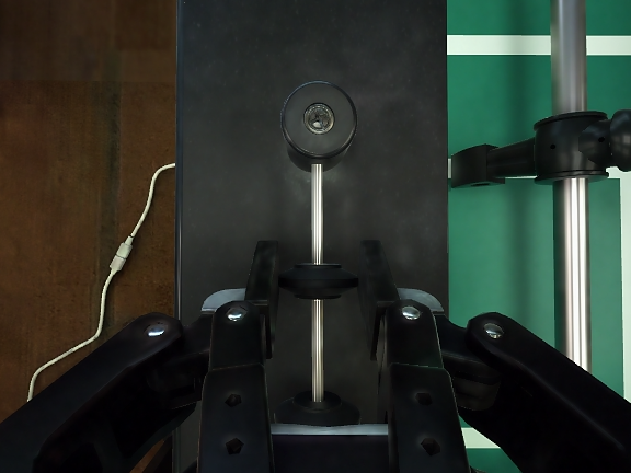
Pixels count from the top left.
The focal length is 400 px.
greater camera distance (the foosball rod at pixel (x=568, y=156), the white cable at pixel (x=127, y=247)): the white cable
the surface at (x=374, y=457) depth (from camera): 7.0 cm
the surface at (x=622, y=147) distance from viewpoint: 18.3 cm
